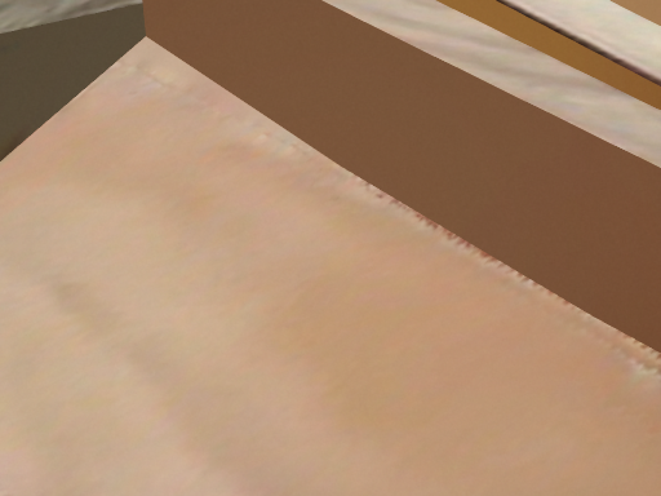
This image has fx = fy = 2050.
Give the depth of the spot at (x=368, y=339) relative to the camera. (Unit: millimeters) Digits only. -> 425
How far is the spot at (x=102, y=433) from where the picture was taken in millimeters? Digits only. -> 432
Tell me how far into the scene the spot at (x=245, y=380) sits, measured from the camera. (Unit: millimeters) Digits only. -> 429
